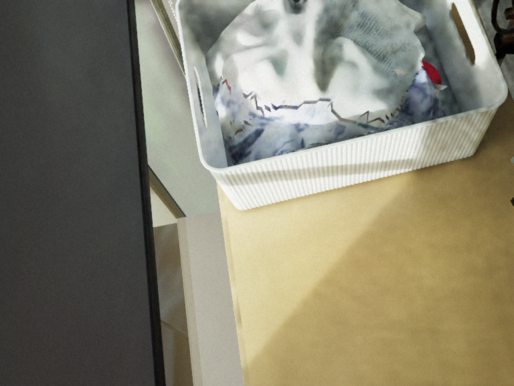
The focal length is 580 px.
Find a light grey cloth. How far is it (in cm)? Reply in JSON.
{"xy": [312, 35], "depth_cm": 75.0}
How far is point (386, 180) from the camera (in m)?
0.839
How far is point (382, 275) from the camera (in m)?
0.788
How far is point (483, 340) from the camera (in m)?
0.738
